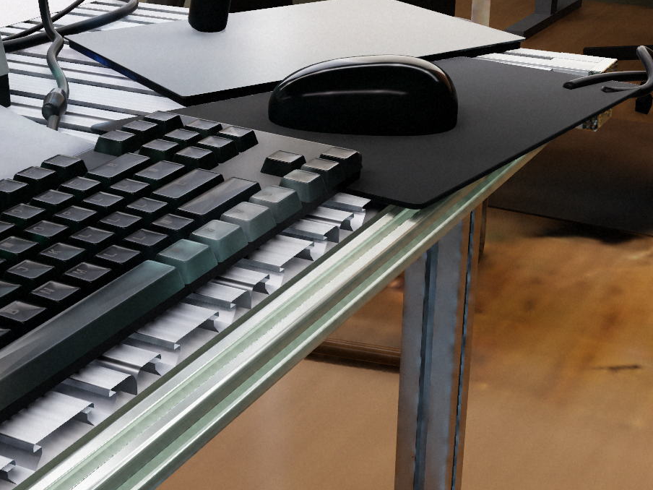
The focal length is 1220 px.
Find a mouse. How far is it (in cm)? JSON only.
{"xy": [359, 95], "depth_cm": 65.7}
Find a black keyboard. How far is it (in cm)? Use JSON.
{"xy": [97, 270], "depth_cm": 44.6}
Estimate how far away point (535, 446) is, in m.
1.769
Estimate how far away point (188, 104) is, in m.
0.721
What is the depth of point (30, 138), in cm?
61.3
